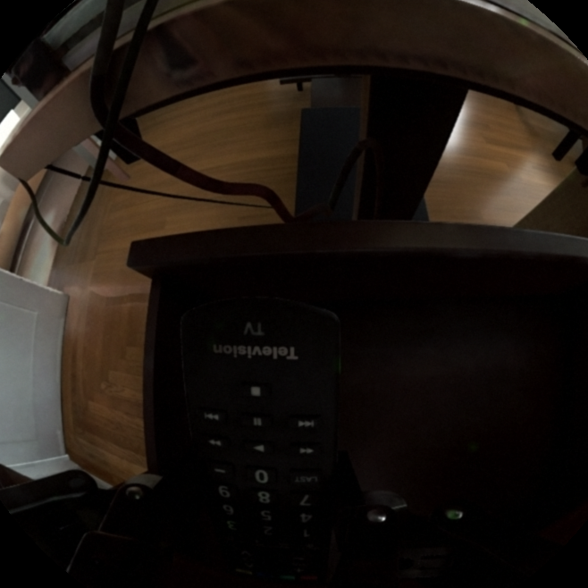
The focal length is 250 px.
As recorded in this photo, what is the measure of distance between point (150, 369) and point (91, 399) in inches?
43.42

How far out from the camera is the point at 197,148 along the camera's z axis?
1.001 meters

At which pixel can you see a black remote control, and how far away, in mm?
[274, 351], 69 mm

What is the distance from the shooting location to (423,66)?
6.2 cm

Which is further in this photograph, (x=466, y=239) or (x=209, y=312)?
(x=466, y=239)

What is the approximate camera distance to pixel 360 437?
6.30 inches

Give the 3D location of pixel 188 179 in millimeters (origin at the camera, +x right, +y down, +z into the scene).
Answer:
(-51, -54, 105)

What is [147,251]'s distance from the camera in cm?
11.7

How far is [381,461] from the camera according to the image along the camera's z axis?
6.00 inches

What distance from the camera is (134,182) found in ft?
3.367

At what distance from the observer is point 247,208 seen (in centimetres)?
85.7

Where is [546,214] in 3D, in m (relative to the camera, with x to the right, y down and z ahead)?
(0.574, -0.180, 0.349)

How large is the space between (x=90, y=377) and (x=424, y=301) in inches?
47.34

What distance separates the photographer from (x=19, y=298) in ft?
2.027

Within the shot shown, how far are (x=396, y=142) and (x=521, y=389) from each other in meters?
0.246

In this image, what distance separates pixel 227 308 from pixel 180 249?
6.1 cm

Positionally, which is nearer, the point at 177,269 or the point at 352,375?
the point at 177,269

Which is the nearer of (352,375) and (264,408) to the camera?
(264,408)
